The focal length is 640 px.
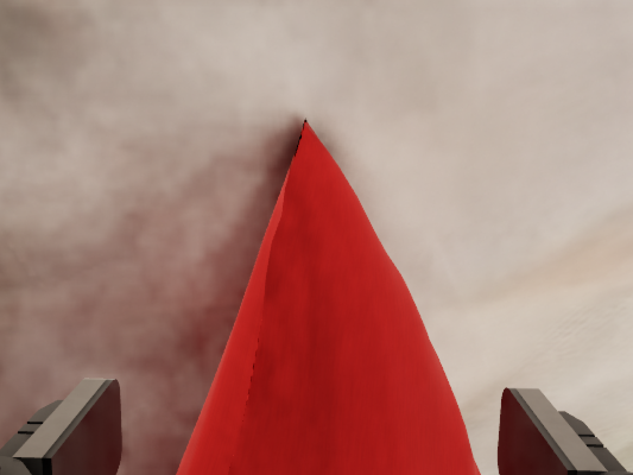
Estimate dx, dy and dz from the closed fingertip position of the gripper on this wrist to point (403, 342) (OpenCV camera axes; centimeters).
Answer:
(2.8, -0.9, 4.6)

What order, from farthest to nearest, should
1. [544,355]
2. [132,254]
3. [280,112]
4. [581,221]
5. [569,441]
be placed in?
[544,355]
[581,221]
[132,254]
[280,112]
[569,441]

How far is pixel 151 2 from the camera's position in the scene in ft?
0.52

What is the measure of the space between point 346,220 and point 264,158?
37 mm

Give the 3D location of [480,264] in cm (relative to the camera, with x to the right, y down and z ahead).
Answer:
(6.9, 1.1, 27.0)

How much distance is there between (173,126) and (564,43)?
0.390 ft

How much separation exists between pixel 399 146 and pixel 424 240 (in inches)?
2.07

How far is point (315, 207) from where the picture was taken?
180mm

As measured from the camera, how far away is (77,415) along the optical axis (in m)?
0.12

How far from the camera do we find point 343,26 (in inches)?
6.84

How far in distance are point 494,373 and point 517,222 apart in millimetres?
127

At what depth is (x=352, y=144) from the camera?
8.11 inches

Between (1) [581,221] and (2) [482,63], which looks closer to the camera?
(2) [482,63]

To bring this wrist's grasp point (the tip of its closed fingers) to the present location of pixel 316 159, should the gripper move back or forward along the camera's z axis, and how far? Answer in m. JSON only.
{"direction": "forward", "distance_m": 0.038}

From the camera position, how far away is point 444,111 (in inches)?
8.00

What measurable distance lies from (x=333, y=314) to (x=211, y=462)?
5.1cm

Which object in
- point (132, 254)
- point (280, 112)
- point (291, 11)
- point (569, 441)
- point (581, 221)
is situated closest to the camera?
point (569, 441)

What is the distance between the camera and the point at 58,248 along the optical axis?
0.706 ft

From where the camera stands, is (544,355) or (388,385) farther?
(544,355)

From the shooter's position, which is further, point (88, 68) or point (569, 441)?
point (88, 68)

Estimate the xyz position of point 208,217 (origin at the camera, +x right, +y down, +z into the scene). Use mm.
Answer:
(-37, -7, 218)

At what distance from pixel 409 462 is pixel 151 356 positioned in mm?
133

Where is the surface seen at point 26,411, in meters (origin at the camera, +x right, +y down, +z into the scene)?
(-0.131, 0.079, 0.288)

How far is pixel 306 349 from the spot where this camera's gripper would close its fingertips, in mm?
24

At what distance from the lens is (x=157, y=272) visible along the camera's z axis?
0.23 metres

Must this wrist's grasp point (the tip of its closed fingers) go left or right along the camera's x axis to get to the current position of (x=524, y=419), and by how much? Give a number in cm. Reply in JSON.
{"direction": "right", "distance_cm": 4.3}

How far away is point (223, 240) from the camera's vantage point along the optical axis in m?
0.23
